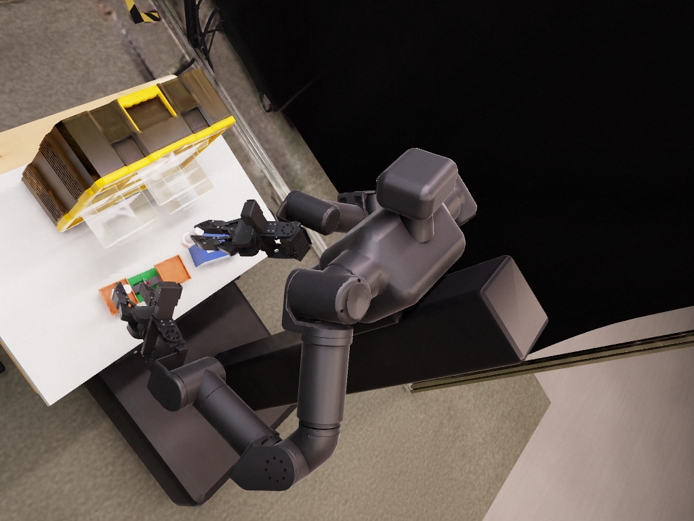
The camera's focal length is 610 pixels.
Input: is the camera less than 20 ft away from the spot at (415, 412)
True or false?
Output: true
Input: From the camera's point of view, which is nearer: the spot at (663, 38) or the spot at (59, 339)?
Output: The spot at (59, 339), by the look of it.
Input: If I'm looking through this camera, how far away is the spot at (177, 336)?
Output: The camera is 4.0 ft from the spot at (177, 336).
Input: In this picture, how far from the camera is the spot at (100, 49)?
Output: The spot at (100, 49) sits about 7.7 ft away.
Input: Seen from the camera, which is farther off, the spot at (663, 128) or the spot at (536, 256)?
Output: Probably the spot at (536, 256).
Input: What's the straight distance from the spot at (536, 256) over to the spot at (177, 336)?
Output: 5.4 ft
